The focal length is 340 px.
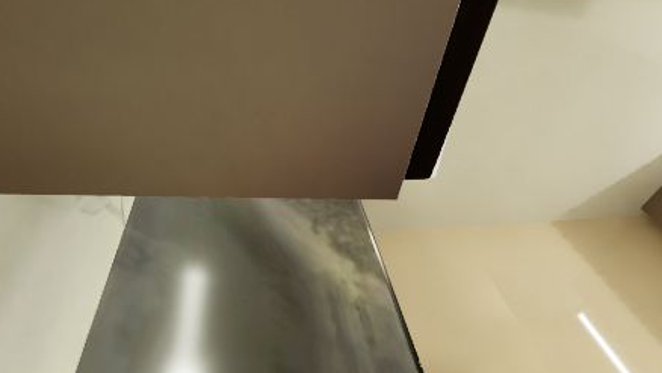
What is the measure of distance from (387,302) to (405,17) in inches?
28.47

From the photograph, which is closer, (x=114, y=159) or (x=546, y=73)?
(x=114, y=159)

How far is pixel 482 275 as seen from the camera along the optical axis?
1867mm

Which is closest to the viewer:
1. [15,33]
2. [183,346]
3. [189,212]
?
[15,33]

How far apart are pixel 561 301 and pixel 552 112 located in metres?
1.010

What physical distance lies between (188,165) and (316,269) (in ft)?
2.374

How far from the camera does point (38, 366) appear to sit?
465 millimetres

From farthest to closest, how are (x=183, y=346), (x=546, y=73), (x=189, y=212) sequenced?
(x=546, y=73)
(x=189, y=212)
(x=183, y=346)

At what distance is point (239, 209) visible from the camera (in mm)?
883

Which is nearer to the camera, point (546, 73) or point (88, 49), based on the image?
point (88, 49)

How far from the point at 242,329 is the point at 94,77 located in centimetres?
66.1

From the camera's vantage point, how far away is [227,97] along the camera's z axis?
0.055 meters

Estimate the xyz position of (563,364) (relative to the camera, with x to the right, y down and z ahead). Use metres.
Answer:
(1.074, 0.825, 1.501)

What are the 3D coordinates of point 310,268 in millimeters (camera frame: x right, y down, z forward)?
(-43, 183, 762)

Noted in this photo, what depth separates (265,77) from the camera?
54mm

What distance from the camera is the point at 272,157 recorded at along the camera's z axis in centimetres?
6.3

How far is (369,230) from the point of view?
87.8 centimetres

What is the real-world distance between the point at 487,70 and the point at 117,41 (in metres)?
1.688

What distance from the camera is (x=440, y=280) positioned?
5.942 ft

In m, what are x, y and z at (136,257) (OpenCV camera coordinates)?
(-0.403, 0.151, 0.736)

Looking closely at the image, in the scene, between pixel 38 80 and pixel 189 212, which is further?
pixel 189 212

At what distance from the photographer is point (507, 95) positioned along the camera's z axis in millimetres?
1600
